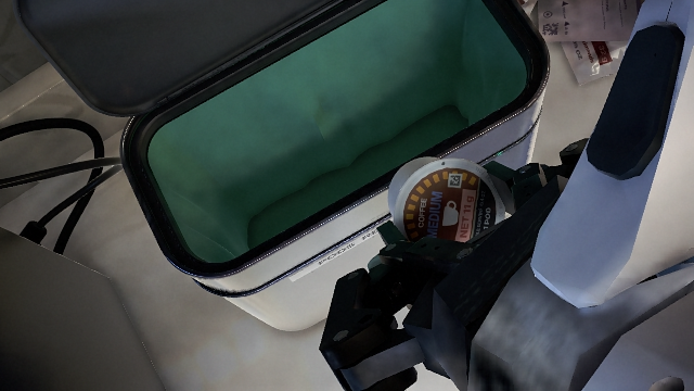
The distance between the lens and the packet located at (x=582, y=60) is 655 mm.
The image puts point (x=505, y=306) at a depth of 165 mm.
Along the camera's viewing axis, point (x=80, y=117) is 658 mm out.
